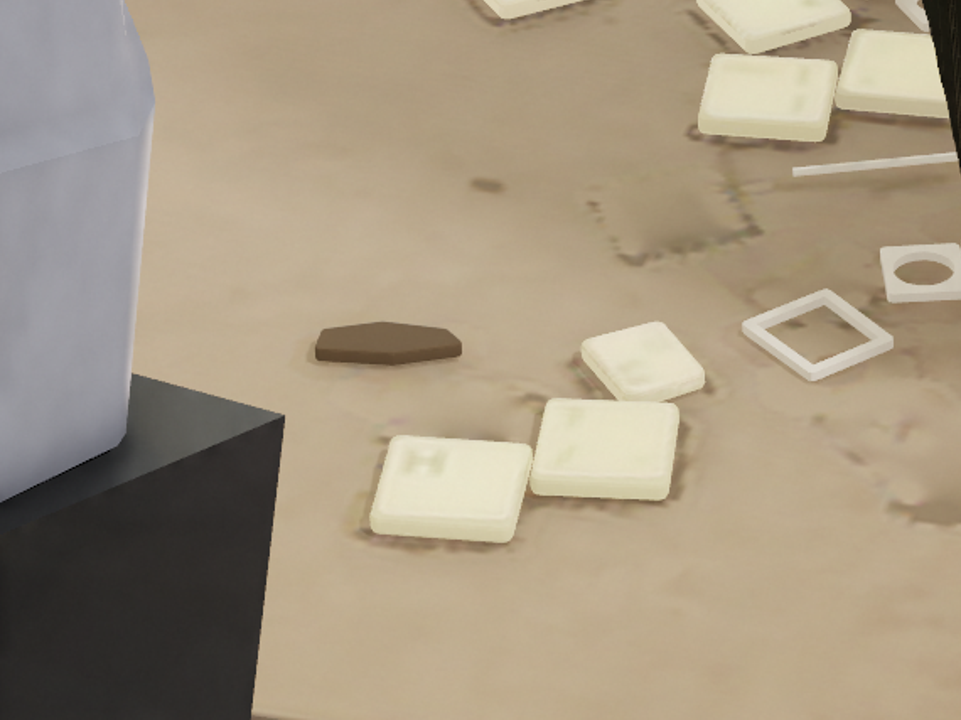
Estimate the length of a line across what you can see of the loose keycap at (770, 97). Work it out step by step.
Physical span ≈ 1.5 cm
Opposite edges: (705, 92), (832, 102)
Span in pixels = √((832 − 705)² + (102 − 92)²) = 127 px
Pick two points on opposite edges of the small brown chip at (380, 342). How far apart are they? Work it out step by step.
Physical span ≈ 1.6 cm
Opposite edges: (317, 339), (461, 347)
Span in pixels = √((461 − 317)² + (347 − 339)²) = 144 px
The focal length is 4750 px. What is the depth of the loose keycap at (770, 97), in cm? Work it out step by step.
Depth = focal length × physical span / span in pixels = 4750 × 1.5 / 127 = 56.1 cm
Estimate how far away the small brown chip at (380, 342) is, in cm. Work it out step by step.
Depth = focal length × physical span / span in pixels = 4750 × 1.6 / 144 = 52.8 cm
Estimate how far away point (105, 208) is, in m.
0.23
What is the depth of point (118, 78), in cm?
23.0
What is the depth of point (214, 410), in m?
0.24
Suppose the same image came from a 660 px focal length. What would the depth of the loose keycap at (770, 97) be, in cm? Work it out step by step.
Depth = focal length × physical span / span in pixels = 660 × 1.5 / 127 = 7.8 cm
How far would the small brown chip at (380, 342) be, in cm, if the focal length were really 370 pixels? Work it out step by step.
Depth = focal length × physical span / span in pixels = 370 × 1.6 / 144 = 4.1 cm
